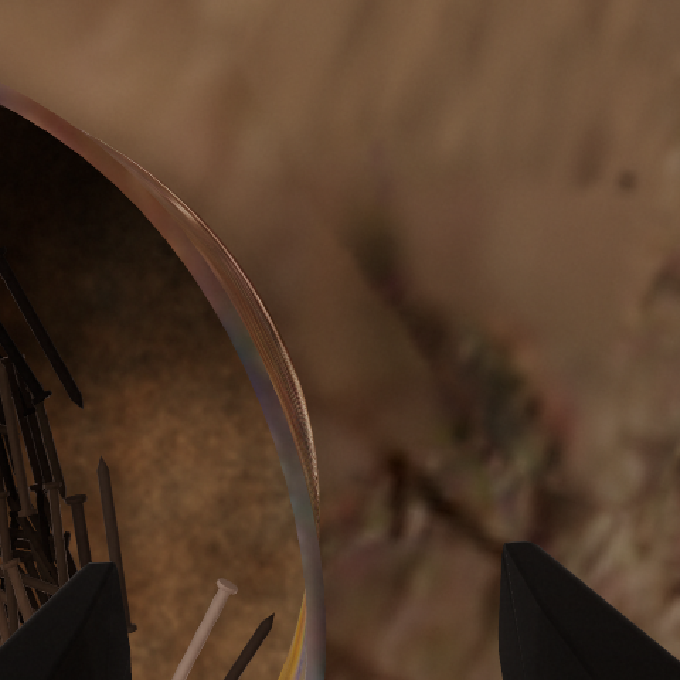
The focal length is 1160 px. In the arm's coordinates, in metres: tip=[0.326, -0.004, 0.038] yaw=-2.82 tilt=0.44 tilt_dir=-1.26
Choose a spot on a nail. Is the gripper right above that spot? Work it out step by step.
Nail: at (12, 285)
Where the gripper would land: (309, 553)
Error right in the picture ≈ -0.034 m
Error up in the picture ≈ 0.034 m
Picture right, in the arm's axes = (cos(yaw), sin(yaw)) = (cos(-2.82), sin(-2.82)) = (-0.949, -0.316)
Picture up, in the arm's axes = (-sin(yaw), cos(yaw)) = (0.316, -0.949)
Move = error right · picture right + error up · picture up = -0.034 · (-0.949, -0.316) + 0.034 · (0.316, -0.949) = (0.043, -0.022) m
Target = tip + move = (0.326, -0.004) + (0.043, -0.022) = (0.369, -0.026) m
Length of the move = √(0.043² + (-0.022)²) = 0.048 m
Lined up (within 0.02 m)? 0.048 ≥ 0.02, so no
